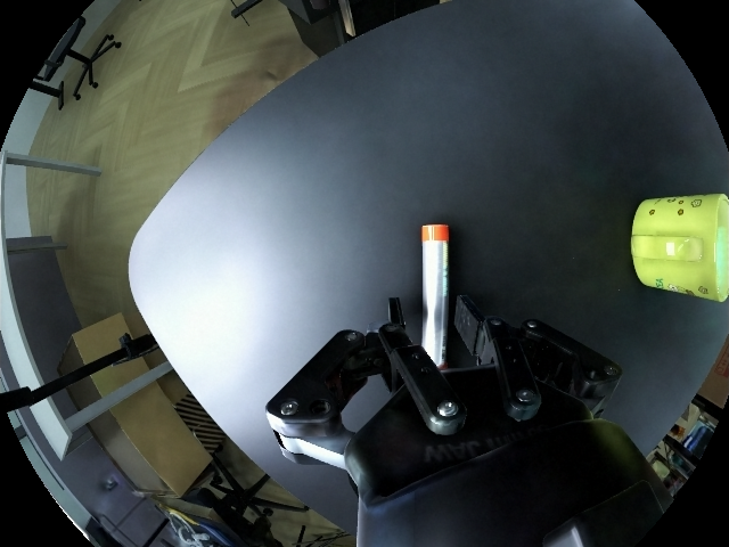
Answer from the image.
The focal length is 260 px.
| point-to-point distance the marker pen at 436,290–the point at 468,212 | 57 millimetres |
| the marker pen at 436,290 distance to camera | 154 millimetres |
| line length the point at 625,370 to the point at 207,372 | 413 millimetres |
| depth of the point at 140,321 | 950 millimetres |
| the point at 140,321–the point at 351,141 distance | 1376 millimetres |
